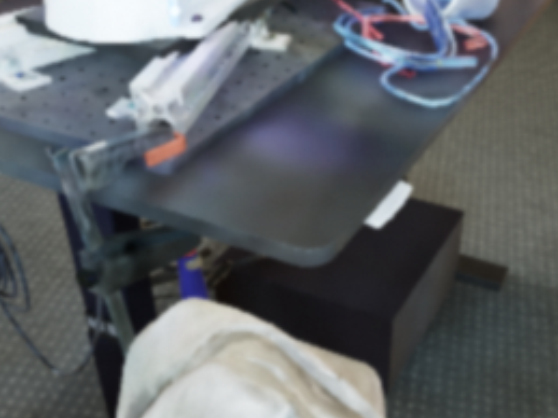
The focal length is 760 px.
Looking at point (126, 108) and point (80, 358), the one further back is point (80, 358).
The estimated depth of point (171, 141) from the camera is 25.8 inches.
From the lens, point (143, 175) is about 25.6 inches away.
